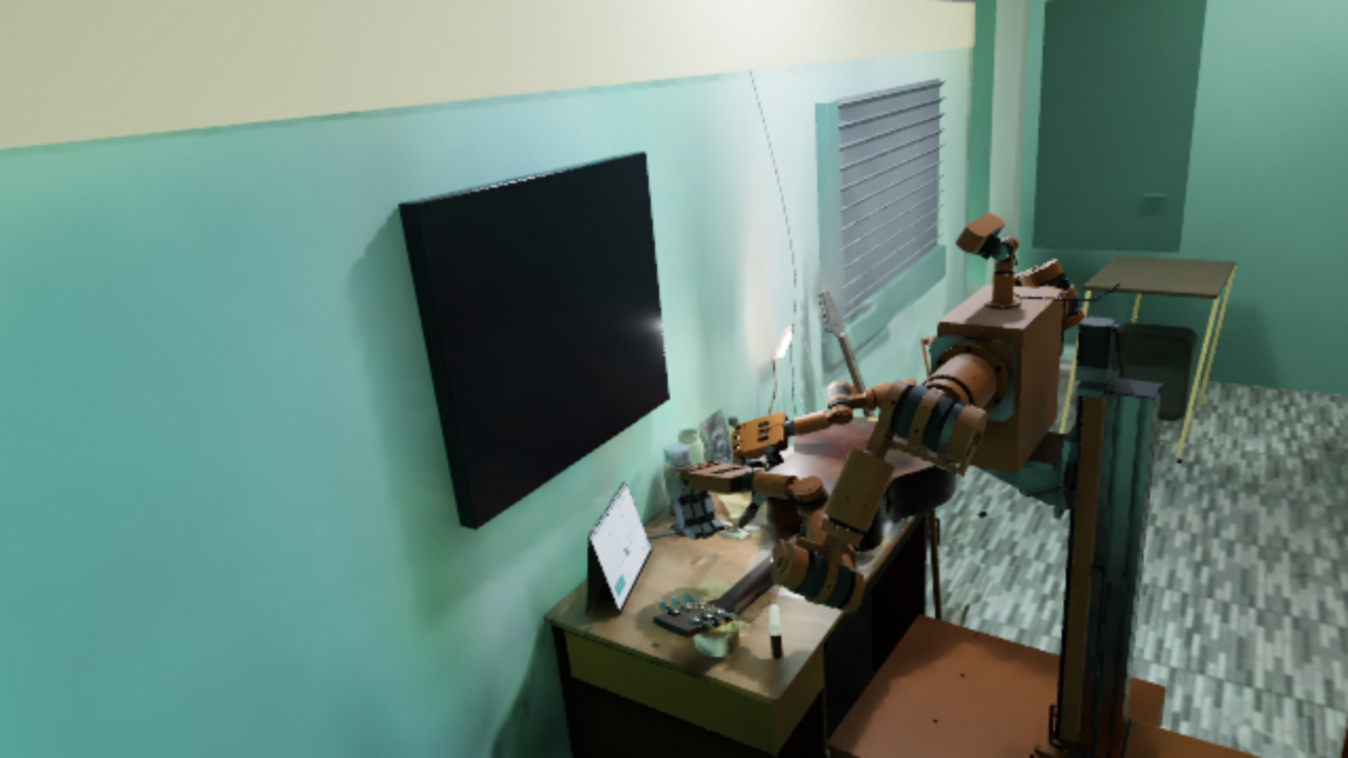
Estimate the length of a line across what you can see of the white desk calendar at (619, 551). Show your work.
Real size ≈ 31.7 cm
Edge pixels: (618, 610), (622, 482)
Size in pixels = √((622 - 618)² + (610 - 482)²) = 128 px
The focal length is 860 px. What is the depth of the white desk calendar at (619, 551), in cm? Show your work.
Distance = focal length × real size / size in pixels = 860 × 31.7 / 128 = 213.0 cm
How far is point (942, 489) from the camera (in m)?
2.249
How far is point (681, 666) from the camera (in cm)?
177.2
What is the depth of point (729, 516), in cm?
234.0
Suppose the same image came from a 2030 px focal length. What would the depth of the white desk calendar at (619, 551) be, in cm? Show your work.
Distance = focal length × real size / size in pixels = 2030 × 31.7 / 128 = 502.7 cm
